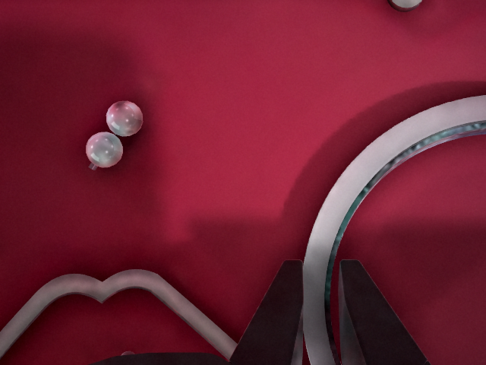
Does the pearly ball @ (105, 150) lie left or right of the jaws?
My answer: left.
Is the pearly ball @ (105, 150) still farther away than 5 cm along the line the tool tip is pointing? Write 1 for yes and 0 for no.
0
